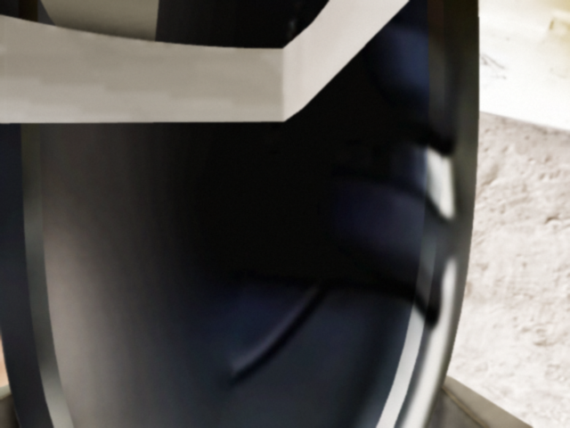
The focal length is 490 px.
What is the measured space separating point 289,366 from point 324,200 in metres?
0.033

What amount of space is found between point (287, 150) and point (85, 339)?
54 mm

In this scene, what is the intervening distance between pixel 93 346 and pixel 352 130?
2.60 inches

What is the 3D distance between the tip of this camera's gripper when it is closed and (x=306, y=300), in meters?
0.031

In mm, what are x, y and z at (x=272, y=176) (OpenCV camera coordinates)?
(-2, -7, 95)

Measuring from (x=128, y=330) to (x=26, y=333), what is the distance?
0.019 meters

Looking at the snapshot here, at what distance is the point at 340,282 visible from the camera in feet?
0.318

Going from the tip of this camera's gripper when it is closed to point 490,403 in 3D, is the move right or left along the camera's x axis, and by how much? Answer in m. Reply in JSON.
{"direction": "right", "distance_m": 0.048}

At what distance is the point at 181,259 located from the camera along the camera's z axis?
0.314ft

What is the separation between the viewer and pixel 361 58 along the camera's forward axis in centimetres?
9.4

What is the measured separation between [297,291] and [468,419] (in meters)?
0.037

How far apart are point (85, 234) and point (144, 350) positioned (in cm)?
2.6

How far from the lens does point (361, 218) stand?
96 millimetres

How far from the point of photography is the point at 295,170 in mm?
95

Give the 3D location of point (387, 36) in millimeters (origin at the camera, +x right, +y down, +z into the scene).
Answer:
(20, -34, 94)

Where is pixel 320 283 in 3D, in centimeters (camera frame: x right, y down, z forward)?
(0.7, 1.4, 9.7)

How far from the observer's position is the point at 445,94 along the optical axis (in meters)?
0.092

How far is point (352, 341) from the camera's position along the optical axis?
0.097m

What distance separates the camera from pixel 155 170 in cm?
9.5

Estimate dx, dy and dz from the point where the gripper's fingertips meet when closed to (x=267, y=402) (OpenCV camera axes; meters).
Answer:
(0.008, -0.003, -0.011)

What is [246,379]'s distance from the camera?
0.097 meters
